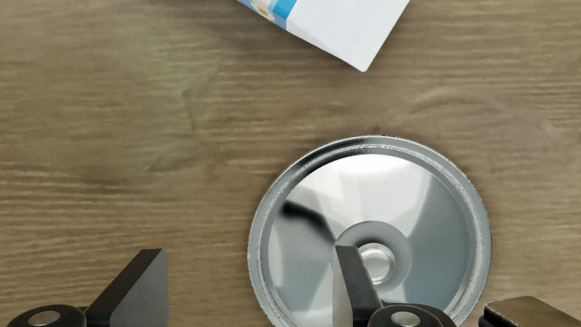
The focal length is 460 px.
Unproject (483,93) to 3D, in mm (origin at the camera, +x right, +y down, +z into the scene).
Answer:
(74, -27, 177)

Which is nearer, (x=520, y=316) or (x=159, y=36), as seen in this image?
(x=520, y=316)

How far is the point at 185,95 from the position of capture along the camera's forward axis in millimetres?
177

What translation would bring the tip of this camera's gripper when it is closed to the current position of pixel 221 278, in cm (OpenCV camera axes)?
(-1.8, 1.7, 6.9)

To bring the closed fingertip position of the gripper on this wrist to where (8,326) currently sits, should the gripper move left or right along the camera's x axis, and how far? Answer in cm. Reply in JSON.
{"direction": "left", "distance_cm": 3.3}

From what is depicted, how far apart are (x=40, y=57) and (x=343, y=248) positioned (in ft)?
0.450

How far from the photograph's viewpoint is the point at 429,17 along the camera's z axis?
0.564 ft

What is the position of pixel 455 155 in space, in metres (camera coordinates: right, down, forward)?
(0.065, -0.003, 0.182)

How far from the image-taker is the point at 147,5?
0.560 feet

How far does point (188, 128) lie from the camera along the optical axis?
7.06 inches

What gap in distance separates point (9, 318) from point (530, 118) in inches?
8.89

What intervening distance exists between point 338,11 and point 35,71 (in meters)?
0.116

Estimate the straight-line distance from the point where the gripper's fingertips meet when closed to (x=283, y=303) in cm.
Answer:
7.5

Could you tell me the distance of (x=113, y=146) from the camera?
0.180 metres

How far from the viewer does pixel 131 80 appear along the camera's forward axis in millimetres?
176

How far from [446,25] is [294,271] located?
0.111m

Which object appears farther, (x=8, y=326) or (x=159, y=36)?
(x=159, y=36)

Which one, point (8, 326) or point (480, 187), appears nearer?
point (8, 326)

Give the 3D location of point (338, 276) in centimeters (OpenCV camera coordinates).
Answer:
(1.1, 2.6, 10.6)

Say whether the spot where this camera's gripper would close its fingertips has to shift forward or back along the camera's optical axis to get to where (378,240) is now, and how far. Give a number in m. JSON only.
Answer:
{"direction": "forward", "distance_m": 0.058}

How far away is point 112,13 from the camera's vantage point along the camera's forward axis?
17.1 centimetres

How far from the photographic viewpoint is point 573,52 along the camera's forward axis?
17.5 centimetres

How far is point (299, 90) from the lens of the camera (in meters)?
0.177

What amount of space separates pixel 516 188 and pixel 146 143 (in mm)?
147

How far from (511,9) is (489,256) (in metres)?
0.095
